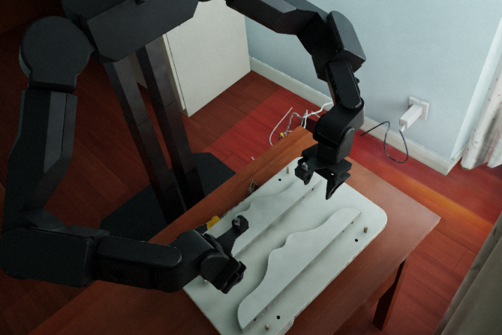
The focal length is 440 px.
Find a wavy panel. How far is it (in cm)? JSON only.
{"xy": [307, 249], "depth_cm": 101.0}
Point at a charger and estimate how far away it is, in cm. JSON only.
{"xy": [416, 107], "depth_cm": 187.8}
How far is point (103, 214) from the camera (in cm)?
211.8
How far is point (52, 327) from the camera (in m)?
1.059
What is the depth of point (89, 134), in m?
2.524
